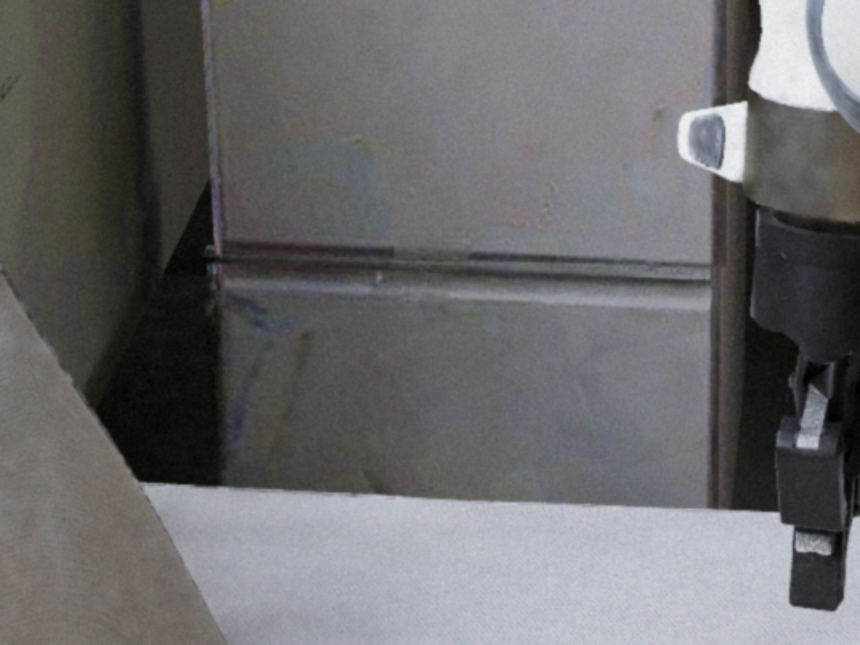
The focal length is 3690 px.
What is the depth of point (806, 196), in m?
1.527
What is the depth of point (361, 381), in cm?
281.1
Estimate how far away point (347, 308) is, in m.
2.787
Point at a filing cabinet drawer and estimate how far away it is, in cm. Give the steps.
Position in the image: (398, 5)
Opposite edges: (212, 65), (728, 68)
Size in pixels = √((728 - 212)² + (68 - 65)²) = 516 px
Real size ≈ 38.0 cm
Distance from the camera = focal length · real size / size in pixels = 3690 · 38.0 / 516 = 271.7 cm
